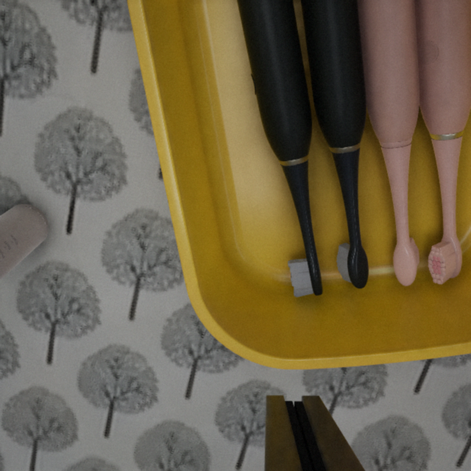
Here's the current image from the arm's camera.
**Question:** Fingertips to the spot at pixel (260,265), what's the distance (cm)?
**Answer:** Approx. 17.1 cm

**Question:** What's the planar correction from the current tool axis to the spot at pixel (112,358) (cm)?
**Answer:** Left: 8.9 cm and down: 3.4 cm

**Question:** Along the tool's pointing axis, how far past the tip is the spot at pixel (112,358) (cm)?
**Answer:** Approx. 19.6 cm

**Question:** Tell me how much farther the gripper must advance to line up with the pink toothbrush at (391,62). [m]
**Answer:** Approx. 0.109 m

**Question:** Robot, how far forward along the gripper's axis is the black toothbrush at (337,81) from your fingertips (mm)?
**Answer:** Approx. 113 mm

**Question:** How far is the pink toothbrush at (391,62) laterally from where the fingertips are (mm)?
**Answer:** Right: 53 mm

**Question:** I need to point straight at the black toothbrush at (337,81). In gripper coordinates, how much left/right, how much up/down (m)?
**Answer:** Right: 0.031 m and up: 0.113 m

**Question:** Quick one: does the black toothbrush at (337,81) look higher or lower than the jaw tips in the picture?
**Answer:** Higher

